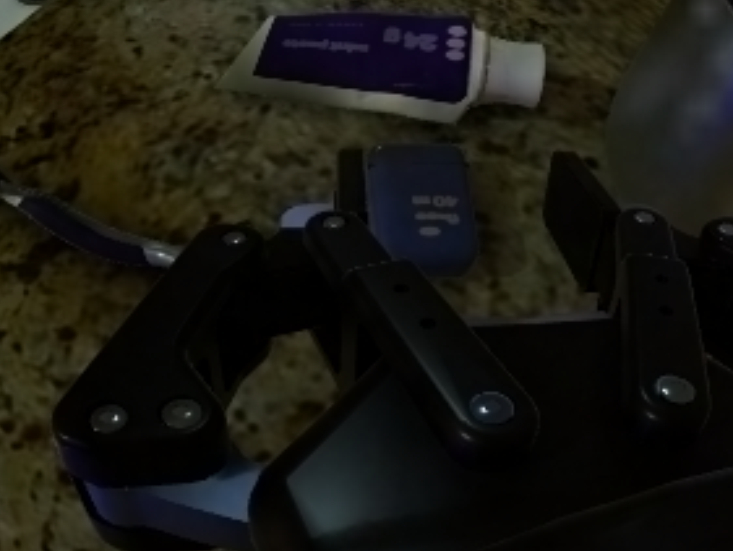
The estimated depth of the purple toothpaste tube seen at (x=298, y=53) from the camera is 25.7 cm.
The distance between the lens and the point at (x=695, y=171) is 18.6 cm.
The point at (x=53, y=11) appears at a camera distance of 27.1 cm.
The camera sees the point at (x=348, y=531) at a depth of 6.7 cm.
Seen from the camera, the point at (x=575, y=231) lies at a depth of 14.7 cm.
